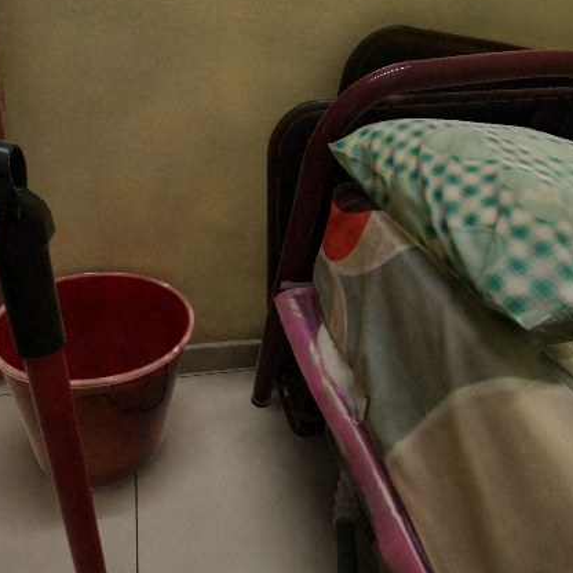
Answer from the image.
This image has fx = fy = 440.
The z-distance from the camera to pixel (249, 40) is 69.8 centimeters.
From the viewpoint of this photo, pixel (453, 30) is 78.3 centimeters away.
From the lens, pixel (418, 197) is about 51.7 centimeters away.
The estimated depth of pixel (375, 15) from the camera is 72.8 centimeters.
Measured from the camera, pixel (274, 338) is 93.7 centimeters away.
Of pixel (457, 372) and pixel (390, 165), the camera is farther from pixel (390, 165).
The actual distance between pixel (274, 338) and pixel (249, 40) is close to 56.5 centimeters.
